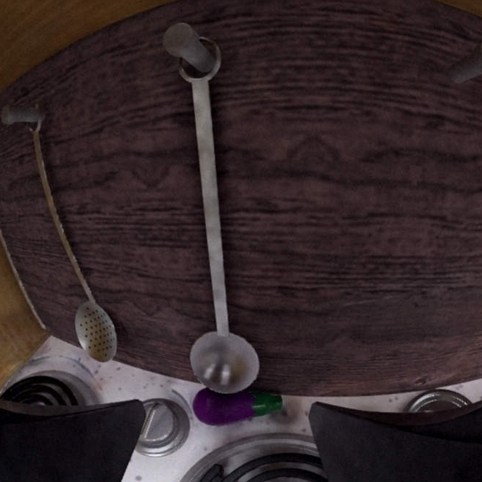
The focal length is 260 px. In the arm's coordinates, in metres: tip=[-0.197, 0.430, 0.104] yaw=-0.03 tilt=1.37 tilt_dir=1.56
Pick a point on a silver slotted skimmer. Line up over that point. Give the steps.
Silver slotted skimmer: at (91, 336)
Spot straight below the gripper: (238, 460)
Error right in the image: about -0.128 m
Error up in the image: about 0.083 m
Image right, in the arm's axes = (cos(yaw), sin(yaw)) = (cos(-0.03), sin(-0.03)) = (1.000, -0.030)
Image up, in the arm's axes = (-sin(yaw), cos(yaw)) = (0.030, 1.000)
Move = error right * image right + error up * image up = -0.128 * (1.000, -0.030) + 0.083 * (0.030, 1.000) = (-0.126, 0.087) m
Goal = tip + move = (-0.197, 0.430) + (-0.126, 0.087) = (-0.323, 0.517) m
Distance to move = sqrt((-0.126)^2 + 0.087^2) = 0.153 m
Lined up before moving (within 0.02 m)? 0.153 >= 0.02, so no
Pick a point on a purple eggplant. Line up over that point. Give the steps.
Purple eggplant: at (223, 408)
Spot straight below the gripper: (238, 460)
Error right in the image: about -0.009 m
Error up in the image: about 0.036 m
Image right, in the arm's axes = (cos(yaw), sin(yaw)) = (cos(-0.03), sin(-0.03)) = (1.000, -0.030)
Image up, in the arm's axes = (-sin(yaw), cos(yaw)) = (0.030, 1.000)
Move = error right * image right + error up * image up = -0.009 * (1.000, -0.030) + 0.036 * (0.030, 1.000) = (-0.008, 0.036) m
Goal = tip + move = (-0.197, 0.430) + (-0.008, 0.036) = (-0.205, 0.466) m
Distance to move = sqrt((-0.008)^2 + 0.036^2) = 0.037 m
Lined up before moving (within 0.02 m)? 0.037 >= 0.02, so no
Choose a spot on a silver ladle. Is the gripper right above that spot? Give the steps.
Silver ladle: at (219, 366)
Spot straight below the gripper: (238, 460)
Error right in the image: about -0.010 m
Error up in the image: about 0.056 m
Image right, in the arm's axes = (cos(yaw), sin(yaw)) = (cos(-0.03), sin(-0.03)) = (1.000, -0.030)
Image up, in the arm's axes = (-sin(yaw), cos(yaw)) = (0.030, 1.000)
Move = error right * image right + error up * image up = -0.010 * (1.000, -0.030) + 0.056 * (0.030, 1.000) = (-0.008, 0.056) m
Goal = tip + move = (-0.197, 0.430) + (-0.008, 0.056) = (-0.205, 0.486) m
Distance to move = sqrt((-0.008)^2 + 0.056^2) = 0.057 m
Lined up (within 0.02 m)? 0.057 >= 0.02, so no
